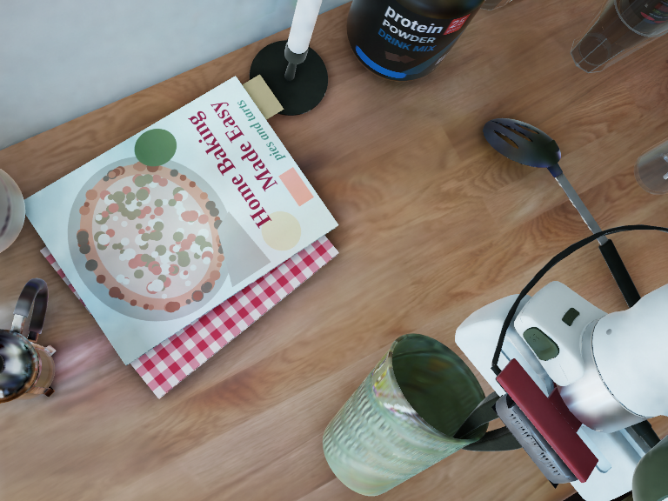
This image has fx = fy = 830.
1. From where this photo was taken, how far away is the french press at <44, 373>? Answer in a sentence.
The picture puts the french press at <44, 373> at a depth of 32.5 inches.
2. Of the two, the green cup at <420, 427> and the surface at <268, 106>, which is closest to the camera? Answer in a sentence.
Of the two, the green cup at <420, 427> and the surface at <268, 106>, the one nearest the camera is the green cup at <420, 427>.
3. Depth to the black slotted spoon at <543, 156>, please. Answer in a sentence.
The black slotted spoon at <543, 156> sits 38.2 inches from the camera.
